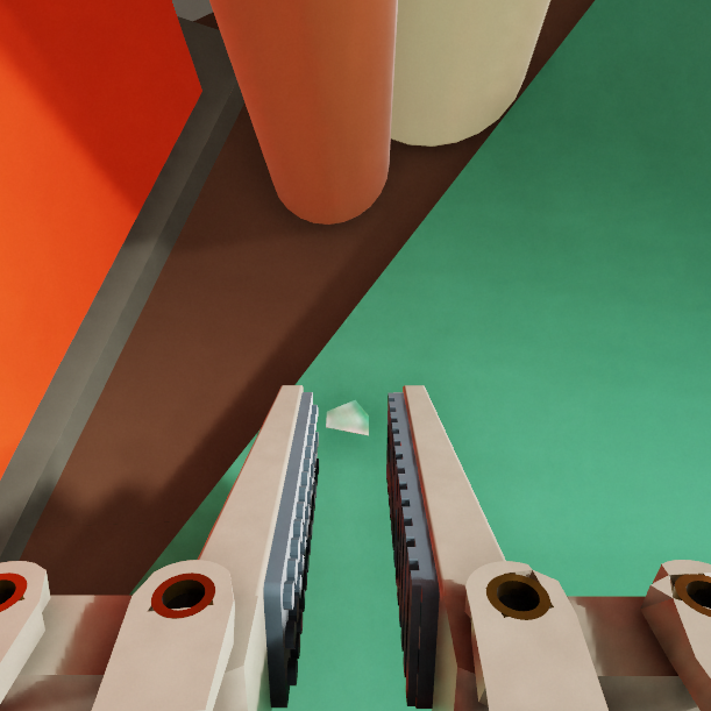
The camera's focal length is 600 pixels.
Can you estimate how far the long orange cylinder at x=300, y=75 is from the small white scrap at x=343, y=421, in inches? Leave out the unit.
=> 3.0
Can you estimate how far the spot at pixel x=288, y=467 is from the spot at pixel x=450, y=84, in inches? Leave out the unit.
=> 4.8
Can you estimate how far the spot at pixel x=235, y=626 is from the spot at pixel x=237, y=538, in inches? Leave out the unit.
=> 0.6
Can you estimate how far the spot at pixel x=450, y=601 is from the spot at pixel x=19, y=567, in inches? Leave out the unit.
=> 1.8
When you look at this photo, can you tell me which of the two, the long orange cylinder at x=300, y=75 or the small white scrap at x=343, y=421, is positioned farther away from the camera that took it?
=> small white scrap
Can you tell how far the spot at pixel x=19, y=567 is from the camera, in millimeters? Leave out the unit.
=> 61
